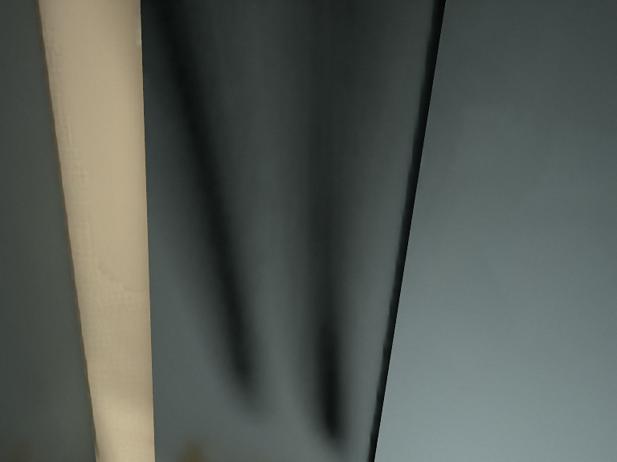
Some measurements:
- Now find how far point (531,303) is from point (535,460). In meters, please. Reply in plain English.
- The vector from point (535,460) to point (531,303) has a length of 0.025 m.
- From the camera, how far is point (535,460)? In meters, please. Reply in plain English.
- Point (535,460) lies at roughly 0.081 m from the camera.
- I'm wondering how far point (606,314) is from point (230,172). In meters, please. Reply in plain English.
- The distance separating point (230,172) and point (606,314) is roughly 0.054 m.
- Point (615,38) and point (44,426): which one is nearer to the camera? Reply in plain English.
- Looking at point (615,38) and point (44,426), the camera sits closer to point (615,38).
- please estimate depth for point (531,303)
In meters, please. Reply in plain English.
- Along the camera's viewing axis, point (531,303) is 0.074 m out.
